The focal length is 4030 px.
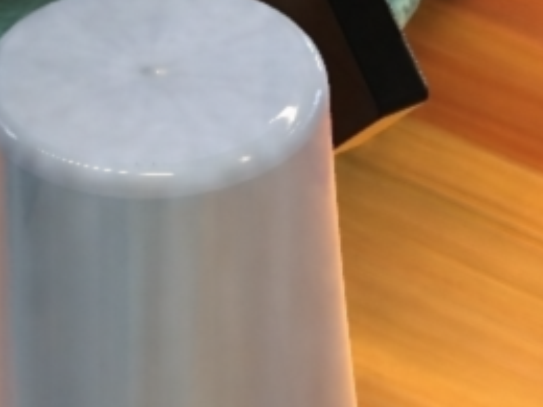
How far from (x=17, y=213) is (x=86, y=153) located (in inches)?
0.49

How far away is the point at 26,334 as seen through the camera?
442mm

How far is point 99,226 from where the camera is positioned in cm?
42.8

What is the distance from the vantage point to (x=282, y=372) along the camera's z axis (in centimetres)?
44.5

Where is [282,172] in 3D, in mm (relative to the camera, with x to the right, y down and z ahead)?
(1, -3, 431)

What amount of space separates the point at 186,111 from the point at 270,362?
0.099 feet

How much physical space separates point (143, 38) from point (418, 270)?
0.286ft

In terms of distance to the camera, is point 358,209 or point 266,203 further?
point 358,209

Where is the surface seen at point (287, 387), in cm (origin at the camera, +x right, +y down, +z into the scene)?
(0.2, 2.0, 44.6)

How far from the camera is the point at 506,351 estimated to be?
507 millimetres

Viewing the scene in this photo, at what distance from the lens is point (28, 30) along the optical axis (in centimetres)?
44.5

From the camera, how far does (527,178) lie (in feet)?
1.757

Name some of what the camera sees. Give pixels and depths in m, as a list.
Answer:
- light blue cup (197, 334): 0.436 m

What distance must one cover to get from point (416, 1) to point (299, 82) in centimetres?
10.8

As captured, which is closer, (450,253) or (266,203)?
(266,203)

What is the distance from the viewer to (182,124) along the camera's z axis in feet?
1.414

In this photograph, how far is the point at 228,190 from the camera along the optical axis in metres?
0.427
